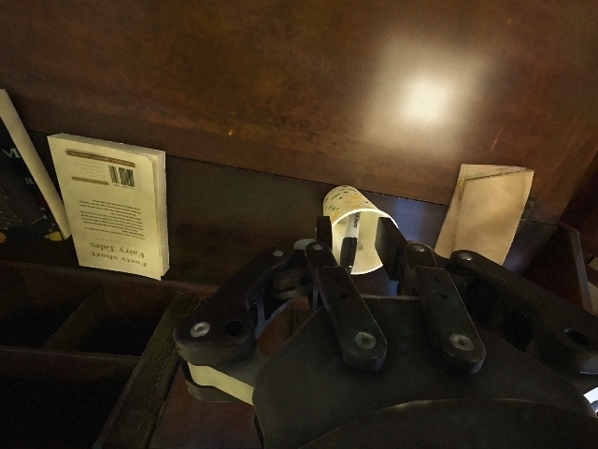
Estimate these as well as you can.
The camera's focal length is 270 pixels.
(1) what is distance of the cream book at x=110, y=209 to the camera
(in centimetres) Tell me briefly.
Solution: The camera is separated from the cream book at x=110, y=209 by 36.7cm.
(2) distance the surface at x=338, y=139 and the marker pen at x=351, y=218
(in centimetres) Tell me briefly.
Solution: The real-world distance between the surface at x=338, y=139 and the marker pen at x=351, y=218 is approximately 11.0cm.
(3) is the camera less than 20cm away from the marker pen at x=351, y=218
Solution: No.
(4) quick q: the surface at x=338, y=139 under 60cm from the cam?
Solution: Yes.
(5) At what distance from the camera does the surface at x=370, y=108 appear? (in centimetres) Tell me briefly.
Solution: The estimated depth of the surface at x=370, y=108 from the camera is 35.4cm.
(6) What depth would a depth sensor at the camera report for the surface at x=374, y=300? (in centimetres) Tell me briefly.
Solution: The estimated depth of the surface at x=374, y=300 from the camera is 9.4cm.
